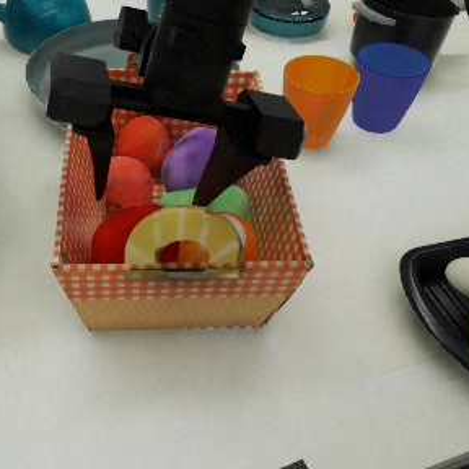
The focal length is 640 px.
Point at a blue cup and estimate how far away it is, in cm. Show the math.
Position in the image: (404, 72)
Edge pixels: (360, 128), (402, 44)
Size in the image = √((402 - 360)² + (128 - 44)²) = 94 px
True size ≈ 10.1 cm
Depth = focal length × true size / size in the image = 640 × 10.1 / 94 = 68.8 cm
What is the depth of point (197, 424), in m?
0.46
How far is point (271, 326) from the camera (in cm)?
52.8
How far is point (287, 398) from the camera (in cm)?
48.0
